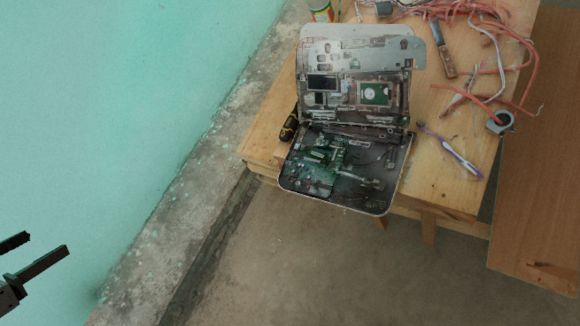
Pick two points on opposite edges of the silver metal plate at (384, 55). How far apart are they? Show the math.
Real span ~ 25.2 cm
Edges: (308, 57), (425, 52)
Span in the image = sqrt((425 - 308)**2 + (57 - 52)**2) = 117 px
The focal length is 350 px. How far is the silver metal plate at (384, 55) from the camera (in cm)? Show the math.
Depth = focal length * real span / span in the image = 350 * 25.2 / 117 = 75.4 cm
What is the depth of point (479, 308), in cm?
127.4
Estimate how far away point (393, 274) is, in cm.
138.9
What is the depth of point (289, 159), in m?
0.833
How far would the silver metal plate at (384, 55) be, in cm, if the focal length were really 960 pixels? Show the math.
Depth = focal length * real span / span in the image = 960 * 25.2 / 117 = 206.8 cm
